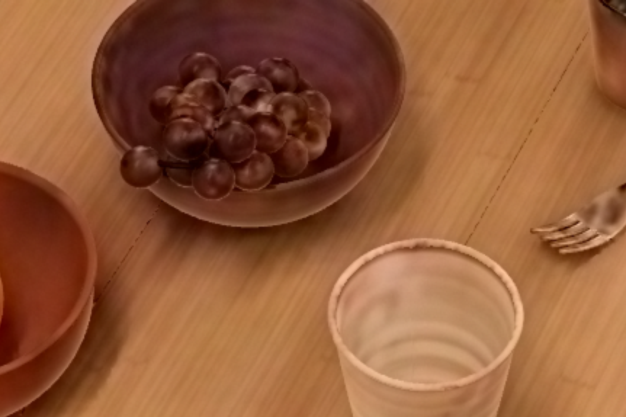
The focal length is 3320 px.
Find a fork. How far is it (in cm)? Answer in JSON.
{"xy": [599, 214], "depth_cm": 168.3}
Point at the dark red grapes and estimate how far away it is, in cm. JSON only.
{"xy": [237, 119], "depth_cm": 158.9}
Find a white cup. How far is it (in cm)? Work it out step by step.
Position in the image: (405, 302)
Opposite edges: (338, 351), (509, 368)
Apparent span = √((509 − 338)² + (368 − 351)²) = 172 px
Physical span ≈ 7.8 cm
Distance = focal length × physical span / apparent span = 3320 × 7.8 / 172 = 150.6 cm
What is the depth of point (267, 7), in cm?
170.1
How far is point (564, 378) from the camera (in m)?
1.62
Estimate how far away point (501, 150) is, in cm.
171.1
